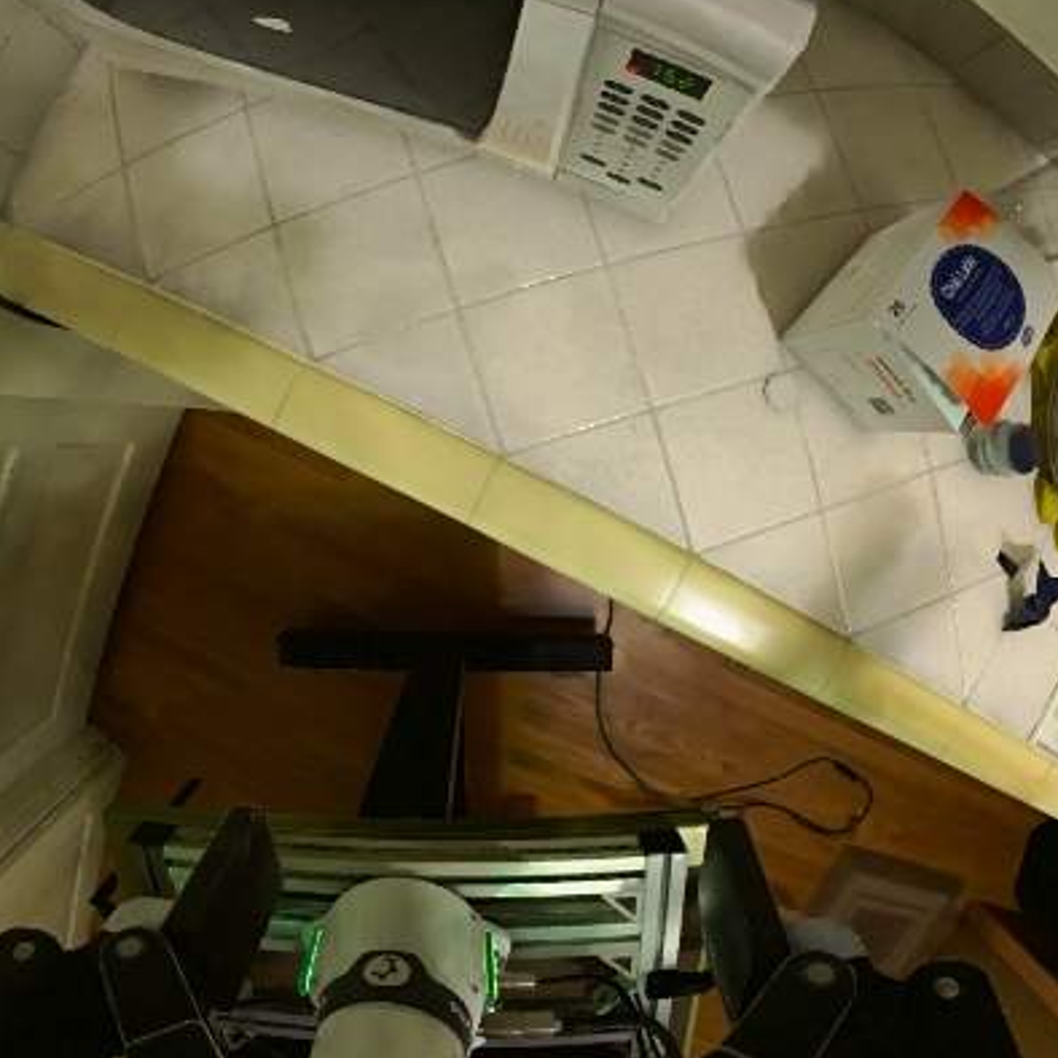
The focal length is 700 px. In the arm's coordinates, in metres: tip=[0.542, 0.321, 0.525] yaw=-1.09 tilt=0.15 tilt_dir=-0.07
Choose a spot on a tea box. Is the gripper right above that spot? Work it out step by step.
Tea box: at (965, 310)
Spot straight below the gripper: (491, 517)
Gap right in the picture ≈ 0.276 m
Gap up in the picture ≈ 0.166 m
Picture right, in the arm's axes = (cos(yaw), sin(yaw)) = (cos(-1.09), sin(-1.09)) = (0.462, -0.887)
Picture up, in the arm's axes = (-sin(yaw), cos(yaw)) = (0.887, 0.462)
Move = gap right × picture right + gap up × picture up = 0.276 × (0.462, -0.887) + 0.166 × (0.887, 0.462) = (0.275, -0.168) m
Goal = tip + move = (0.542, 0.321) + (0.275, -0.168) = (0.817, 0.153) m
Distance to move = √(0.275² + (-0.168)²) = 0.322 m
Lined up (within 0.02 m)? 0.322 ≥ 0.02, so no
